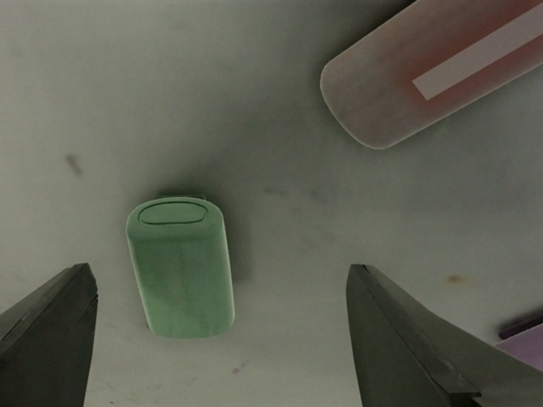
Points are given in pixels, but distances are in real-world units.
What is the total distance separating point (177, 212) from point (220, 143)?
1.9cm

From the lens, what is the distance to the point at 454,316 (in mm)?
206

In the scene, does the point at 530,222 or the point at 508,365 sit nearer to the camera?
the point at 508,365

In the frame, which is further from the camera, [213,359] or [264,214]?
[213,359]

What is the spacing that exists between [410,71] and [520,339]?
106 mm

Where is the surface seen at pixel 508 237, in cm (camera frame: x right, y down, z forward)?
(6.3, 0.9, 18.2)

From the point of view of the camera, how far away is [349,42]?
14.0 centimetres

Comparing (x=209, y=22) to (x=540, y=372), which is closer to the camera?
(x=540, y=372)

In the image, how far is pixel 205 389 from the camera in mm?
231

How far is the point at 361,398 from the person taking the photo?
14.2cm

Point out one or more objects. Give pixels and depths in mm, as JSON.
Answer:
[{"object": "green pen cap", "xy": [169, 273], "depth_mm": 160}]

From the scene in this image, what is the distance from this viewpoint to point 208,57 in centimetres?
14.2

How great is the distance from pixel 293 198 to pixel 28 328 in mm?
80

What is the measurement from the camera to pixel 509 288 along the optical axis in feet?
0.648

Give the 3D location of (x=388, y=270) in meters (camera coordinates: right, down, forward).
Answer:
(0.033, 0.019, 0.190)

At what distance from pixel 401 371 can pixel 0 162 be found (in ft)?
0.352

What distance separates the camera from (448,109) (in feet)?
0.443

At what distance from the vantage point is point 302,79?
0.146 m
